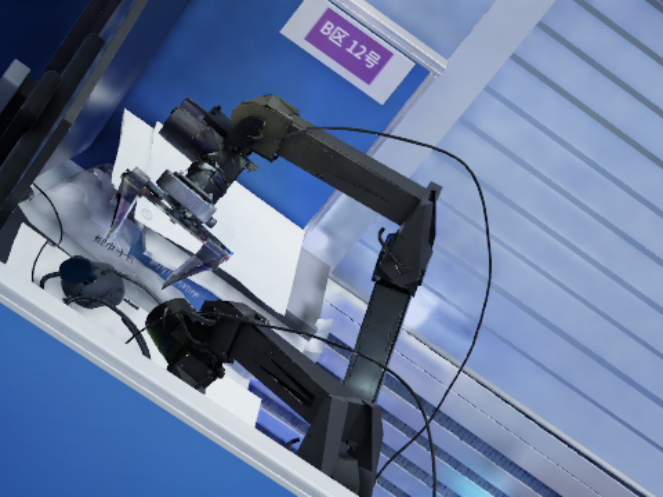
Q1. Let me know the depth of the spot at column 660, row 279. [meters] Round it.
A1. Roughly 3.4 m from the viewpoint.

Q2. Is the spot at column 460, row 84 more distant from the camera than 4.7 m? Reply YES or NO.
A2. NO

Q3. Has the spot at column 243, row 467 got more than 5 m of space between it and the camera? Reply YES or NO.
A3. NO

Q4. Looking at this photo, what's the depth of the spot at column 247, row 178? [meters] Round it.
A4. Estimated at 3.4 m.

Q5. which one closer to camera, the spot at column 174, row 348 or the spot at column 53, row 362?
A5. the spot at column 53, row 362

